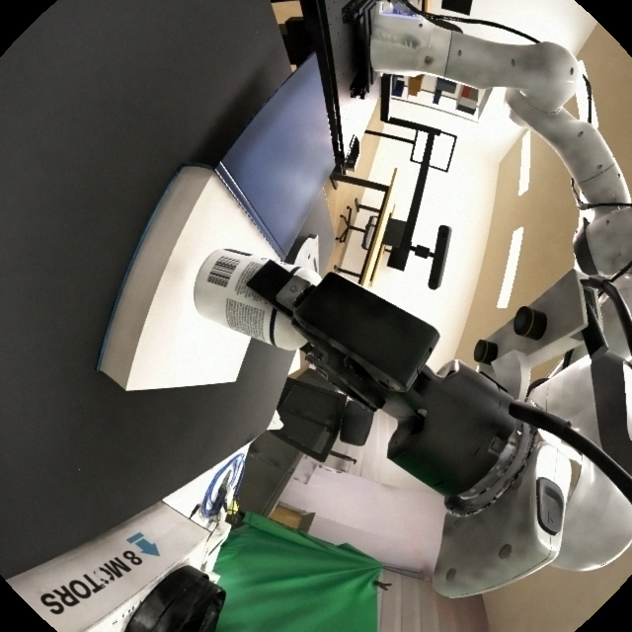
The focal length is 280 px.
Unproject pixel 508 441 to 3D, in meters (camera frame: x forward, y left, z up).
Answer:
(0.113, -0.101, -0.066)

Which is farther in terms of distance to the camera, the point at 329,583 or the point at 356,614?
the point at 329,583

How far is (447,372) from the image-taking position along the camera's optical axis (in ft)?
0.466

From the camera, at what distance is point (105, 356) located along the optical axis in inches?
7.80

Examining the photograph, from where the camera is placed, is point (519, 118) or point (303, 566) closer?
point (519, 118)

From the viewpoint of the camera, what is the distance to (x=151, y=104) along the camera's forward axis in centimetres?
15.4

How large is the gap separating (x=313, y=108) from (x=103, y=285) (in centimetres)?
31.9

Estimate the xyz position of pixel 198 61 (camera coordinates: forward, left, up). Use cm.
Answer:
(16.8, 10.8, 23.6)

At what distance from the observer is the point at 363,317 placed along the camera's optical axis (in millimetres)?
112

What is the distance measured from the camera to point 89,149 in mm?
126

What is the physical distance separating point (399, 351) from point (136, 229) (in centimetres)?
22.9

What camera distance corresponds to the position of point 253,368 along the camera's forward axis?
0.591 meters

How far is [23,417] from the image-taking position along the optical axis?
0.394ft

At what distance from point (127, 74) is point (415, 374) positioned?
10.49 inches

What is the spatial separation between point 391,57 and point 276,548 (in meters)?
2.029

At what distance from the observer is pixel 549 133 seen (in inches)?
12.56

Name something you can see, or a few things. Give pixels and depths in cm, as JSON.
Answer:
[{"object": "blue cable", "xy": [211, 489], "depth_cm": 58.6}, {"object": "white box", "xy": [143, 330], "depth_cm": 19.9}]

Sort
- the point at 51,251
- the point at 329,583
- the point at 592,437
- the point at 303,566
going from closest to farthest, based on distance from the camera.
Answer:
the point at 592,437, the point at 51,251, the point at 329,583, the point at 303,566
